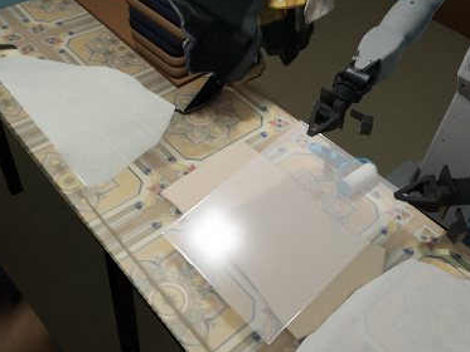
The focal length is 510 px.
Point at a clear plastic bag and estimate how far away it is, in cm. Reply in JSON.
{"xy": [287, 229], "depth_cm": 99.3}
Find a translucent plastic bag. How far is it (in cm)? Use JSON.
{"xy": [57, 96], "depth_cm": 128.4}
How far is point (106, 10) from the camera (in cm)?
165.3
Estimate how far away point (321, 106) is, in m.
1.155
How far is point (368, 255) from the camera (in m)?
1.057
